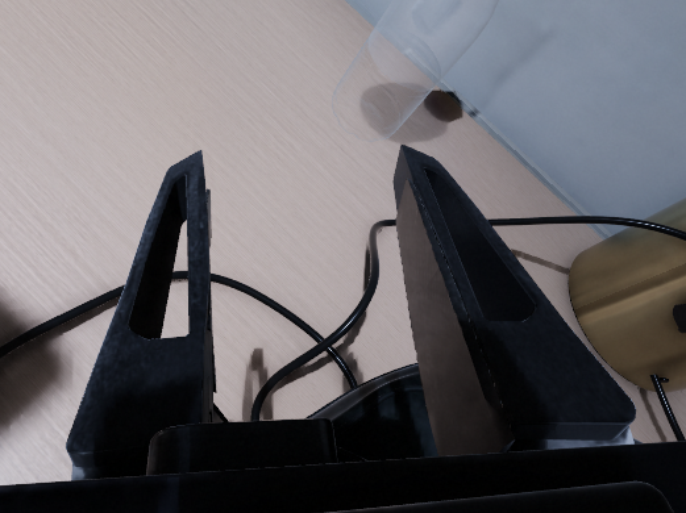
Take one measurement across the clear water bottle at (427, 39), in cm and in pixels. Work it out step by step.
True size ~ 5.7 cm
Edges: (387, 8), (456, 62)
Size in pixels = sqrt((456 - 387)**2 + (62 - 8)**2) = 88 px
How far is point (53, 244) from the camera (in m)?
0.297
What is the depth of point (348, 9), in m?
0.491
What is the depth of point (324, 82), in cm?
43.5
